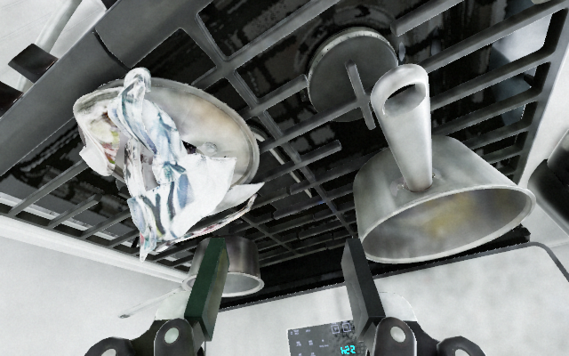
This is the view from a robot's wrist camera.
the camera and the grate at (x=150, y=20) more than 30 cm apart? No.
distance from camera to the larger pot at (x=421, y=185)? 21.7 cm.
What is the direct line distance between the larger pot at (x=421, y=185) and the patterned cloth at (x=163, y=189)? 23.8 cm.
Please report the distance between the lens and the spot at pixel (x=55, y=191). 39.0 cm.
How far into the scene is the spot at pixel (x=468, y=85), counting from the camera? 24.8 cm.
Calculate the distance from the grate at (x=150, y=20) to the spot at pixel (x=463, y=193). 43.0 cm.
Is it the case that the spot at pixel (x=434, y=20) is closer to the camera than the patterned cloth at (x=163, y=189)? No.
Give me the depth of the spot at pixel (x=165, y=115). 20.9 cm.
